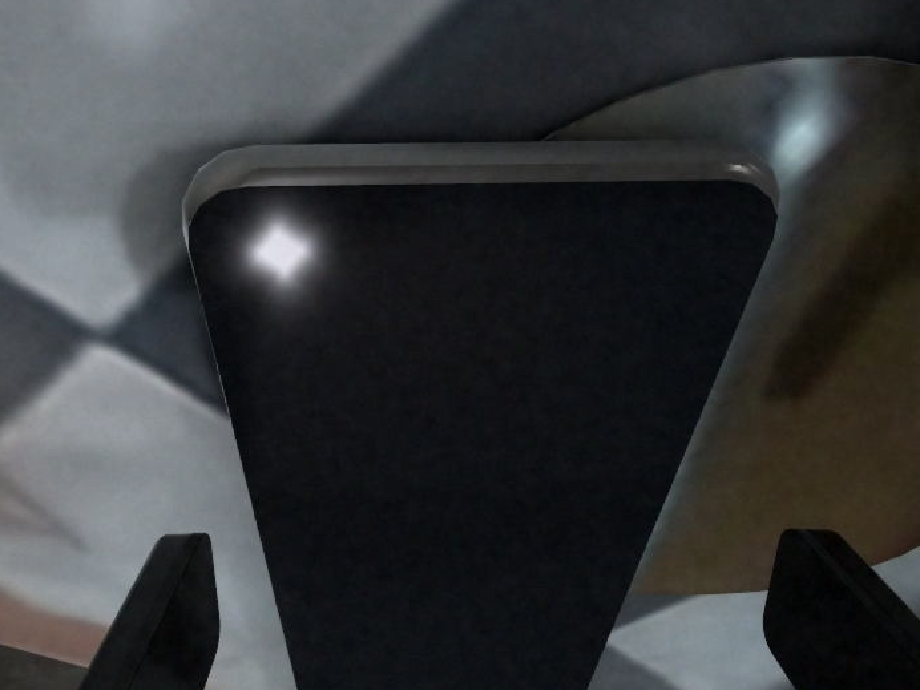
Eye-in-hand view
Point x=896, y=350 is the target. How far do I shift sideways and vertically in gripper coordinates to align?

6.9 cm right / 3.2 cm up

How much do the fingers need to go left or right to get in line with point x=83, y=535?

8.2 cm left

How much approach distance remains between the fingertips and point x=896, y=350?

about 0.5 cm

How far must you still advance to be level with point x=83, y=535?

about 1.8 cm

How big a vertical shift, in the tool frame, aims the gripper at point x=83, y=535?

1.5 cm down

